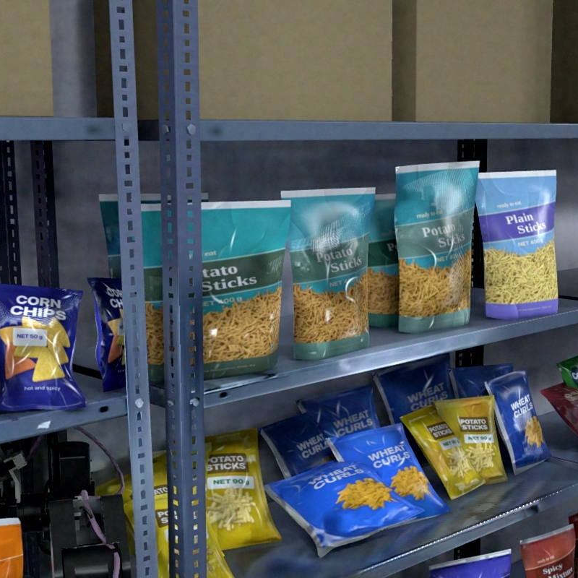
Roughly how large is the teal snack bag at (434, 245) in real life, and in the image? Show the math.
Real size ≈ 31.4 cm
Edge pixels: (431, 331), (437, 163)
Size in pixels = sqrt((437 - 431)^2 + (331 - 163)^2) = 168 px
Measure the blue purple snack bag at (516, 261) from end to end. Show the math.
Real size ≈ 29.9 cm
Edge pixels: (515, 171), (517, 318)
Size in pixels = sqrt((517 - 515)^2 + (318 - 171)^2) = 147 px
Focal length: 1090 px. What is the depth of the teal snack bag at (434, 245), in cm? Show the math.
Depth = focal length * real size / size in pixels = 1090 * 31.4 / 168 = 203.7 cm
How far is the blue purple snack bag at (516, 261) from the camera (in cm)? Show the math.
Depth = focal length * real size / size in pixels = 1090 * 29.9 / 147 = 221.7 cm
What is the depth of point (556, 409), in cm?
263.7
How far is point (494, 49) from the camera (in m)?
2.140
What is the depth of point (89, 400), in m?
1.491
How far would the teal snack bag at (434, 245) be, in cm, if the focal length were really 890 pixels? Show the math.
Depth = focal length * real size / size in pixels = 890 * 31.4 / 168 = 166.3 cm
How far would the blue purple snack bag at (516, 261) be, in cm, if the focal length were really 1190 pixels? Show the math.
Depth = focal length * real size / size in pixels = 1190 * 29.9 / 147 = 242.0 cm
